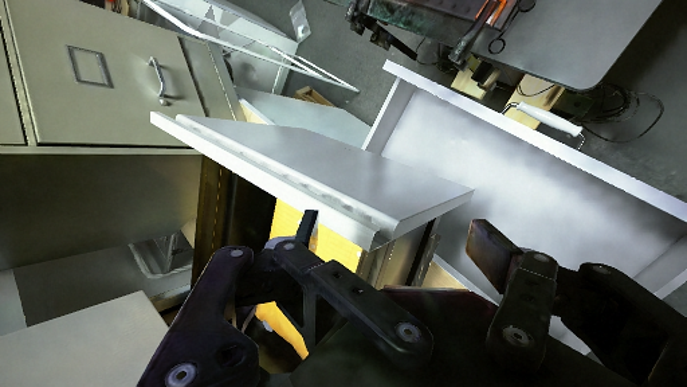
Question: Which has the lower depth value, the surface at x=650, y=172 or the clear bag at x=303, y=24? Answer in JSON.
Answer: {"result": "surface at x=650, y=172"}

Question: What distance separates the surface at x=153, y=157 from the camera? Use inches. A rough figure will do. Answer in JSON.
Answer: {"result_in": 23}

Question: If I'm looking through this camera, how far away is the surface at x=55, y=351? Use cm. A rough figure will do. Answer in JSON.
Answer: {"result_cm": 35}

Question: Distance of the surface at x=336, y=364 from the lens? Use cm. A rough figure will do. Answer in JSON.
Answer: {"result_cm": 6}

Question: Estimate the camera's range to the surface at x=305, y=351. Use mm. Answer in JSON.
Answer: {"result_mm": 529}

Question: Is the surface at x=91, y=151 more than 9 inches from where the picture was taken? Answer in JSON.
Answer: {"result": true}

